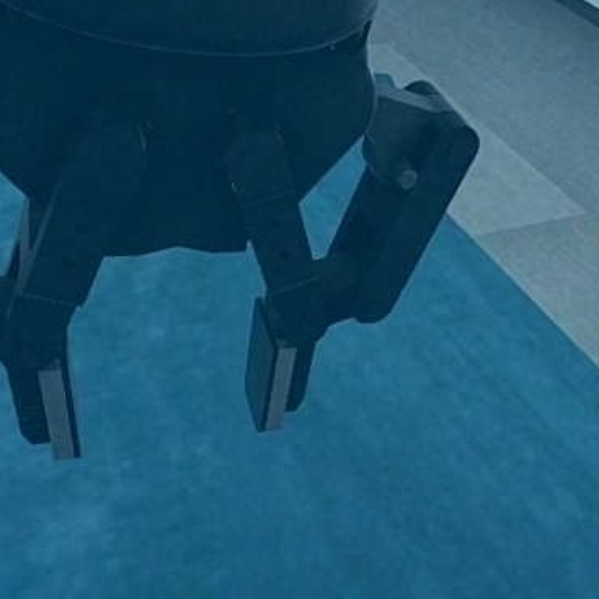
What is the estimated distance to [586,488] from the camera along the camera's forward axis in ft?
1.30

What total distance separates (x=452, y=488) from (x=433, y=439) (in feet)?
0.12

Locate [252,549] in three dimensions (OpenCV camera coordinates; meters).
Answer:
(-0.024, 0.126, 0.346)

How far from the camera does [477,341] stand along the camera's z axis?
0.48 metres

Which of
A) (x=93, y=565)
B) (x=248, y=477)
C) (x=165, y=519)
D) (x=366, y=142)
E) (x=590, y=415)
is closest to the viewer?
(x=366, y=142)

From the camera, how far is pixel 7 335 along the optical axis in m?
0.16

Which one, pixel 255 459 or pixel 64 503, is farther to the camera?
pixel 255 459

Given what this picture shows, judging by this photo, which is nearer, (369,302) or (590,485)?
(369,302)

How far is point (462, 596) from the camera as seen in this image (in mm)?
337

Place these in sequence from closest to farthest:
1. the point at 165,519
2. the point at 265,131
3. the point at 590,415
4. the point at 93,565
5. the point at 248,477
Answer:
the point at 265,131 → the point at 93,565 → the point at 165,519 → the point at 248,477 → the point at 590,415

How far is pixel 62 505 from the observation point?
354 millimetres

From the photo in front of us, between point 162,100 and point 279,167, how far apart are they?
25 mm

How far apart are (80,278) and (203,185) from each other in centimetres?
3.2

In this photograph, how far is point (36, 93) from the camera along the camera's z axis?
129 mm

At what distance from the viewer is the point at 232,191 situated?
15.2cm

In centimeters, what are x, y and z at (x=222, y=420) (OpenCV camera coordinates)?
(-4.4, 7.1, 40.5)

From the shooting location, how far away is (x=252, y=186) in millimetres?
142

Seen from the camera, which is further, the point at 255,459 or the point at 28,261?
the point at 255,459

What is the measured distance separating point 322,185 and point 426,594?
1.232ft

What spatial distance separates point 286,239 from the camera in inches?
6.13

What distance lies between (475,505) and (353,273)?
24.6cm

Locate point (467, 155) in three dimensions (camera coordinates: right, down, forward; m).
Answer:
(0.039, -0.034, 0.160)

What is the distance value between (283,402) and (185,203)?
0.07 meters
